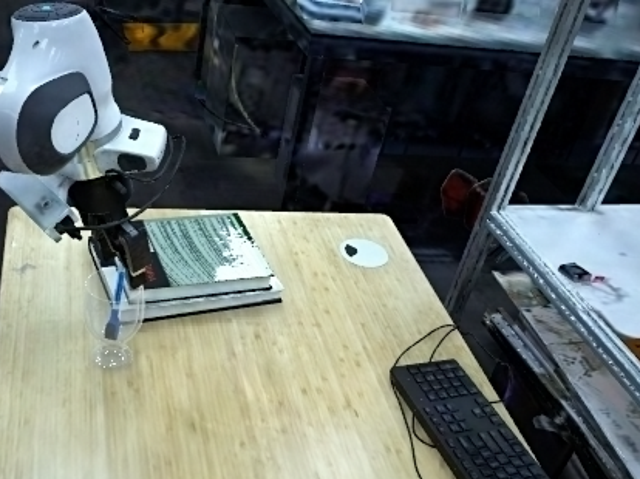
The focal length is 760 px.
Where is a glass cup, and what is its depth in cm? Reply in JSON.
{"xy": [113, 323], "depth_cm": 103.8}
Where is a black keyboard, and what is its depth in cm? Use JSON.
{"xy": [461, 421], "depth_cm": 109.7}
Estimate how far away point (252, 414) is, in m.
1.079
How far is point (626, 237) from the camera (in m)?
1.676
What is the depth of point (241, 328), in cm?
122.6
